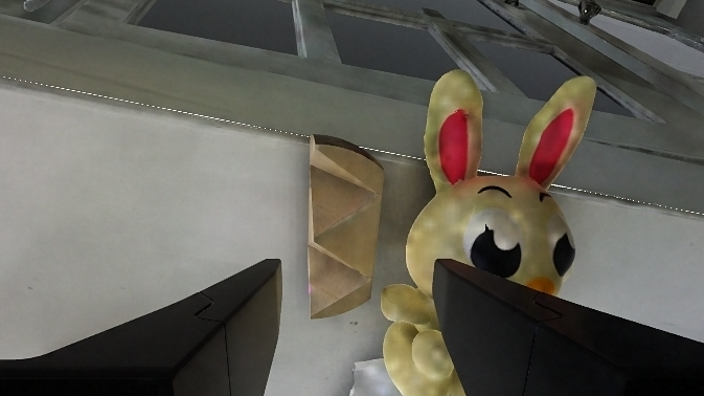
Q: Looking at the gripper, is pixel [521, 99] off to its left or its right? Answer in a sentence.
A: Relative to the gripper, pixel [521, 99] is on the right.
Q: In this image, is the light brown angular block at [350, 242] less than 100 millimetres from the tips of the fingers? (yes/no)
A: Yes.
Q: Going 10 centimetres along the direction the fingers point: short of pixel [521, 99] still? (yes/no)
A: Yes.
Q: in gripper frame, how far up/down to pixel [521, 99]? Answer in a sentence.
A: The up/down offset of pixel [521, 99] from the tool axis, in the tool frame, is 16 millimetres down.
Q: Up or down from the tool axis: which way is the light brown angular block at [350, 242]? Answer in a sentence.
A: For pointing at the light brown angular block at [350, 242], the required vertical shift in the gripper's frame is down.
